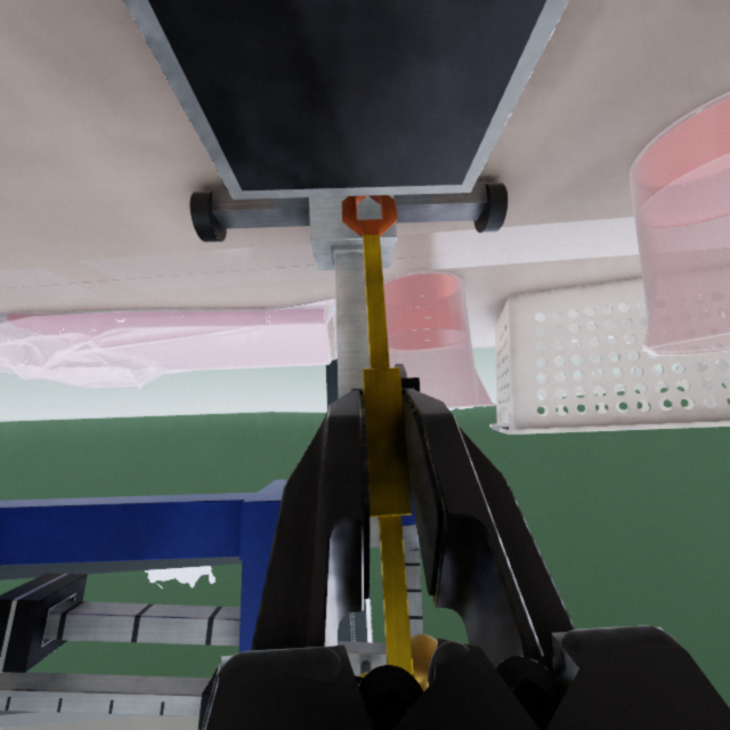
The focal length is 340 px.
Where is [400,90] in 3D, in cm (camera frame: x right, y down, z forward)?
(0.7, -5.7, 7.0)

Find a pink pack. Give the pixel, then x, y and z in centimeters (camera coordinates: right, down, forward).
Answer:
(280, 339), at (-10.6, -3.2, 42.2)

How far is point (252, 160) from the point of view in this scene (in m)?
0.086

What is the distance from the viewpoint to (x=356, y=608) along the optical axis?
0.215ft

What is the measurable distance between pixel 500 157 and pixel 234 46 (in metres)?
0.142

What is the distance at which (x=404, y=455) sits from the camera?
9.2 cm

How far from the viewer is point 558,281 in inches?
12.86

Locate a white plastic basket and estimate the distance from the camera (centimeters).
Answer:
(518, 404), 33.1 centimeters

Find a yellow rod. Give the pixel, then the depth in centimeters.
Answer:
(380, 390), 9.7 centimeters

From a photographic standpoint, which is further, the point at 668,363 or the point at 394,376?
the point at 668,363

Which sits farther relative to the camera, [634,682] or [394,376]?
[394,376]

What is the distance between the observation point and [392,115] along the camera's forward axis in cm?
7.6

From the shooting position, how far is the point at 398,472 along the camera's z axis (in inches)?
3.56

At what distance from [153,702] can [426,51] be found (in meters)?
0.188

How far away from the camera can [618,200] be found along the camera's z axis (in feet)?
0.663

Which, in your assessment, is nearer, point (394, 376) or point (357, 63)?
point (357, 63)

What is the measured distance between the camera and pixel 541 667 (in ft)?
0.084

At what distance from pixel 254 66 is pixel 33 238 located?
0.773 feet

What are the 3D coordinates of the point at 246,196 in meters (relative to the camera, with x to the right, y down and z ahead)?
(-0.035, -0.050, 0.100)
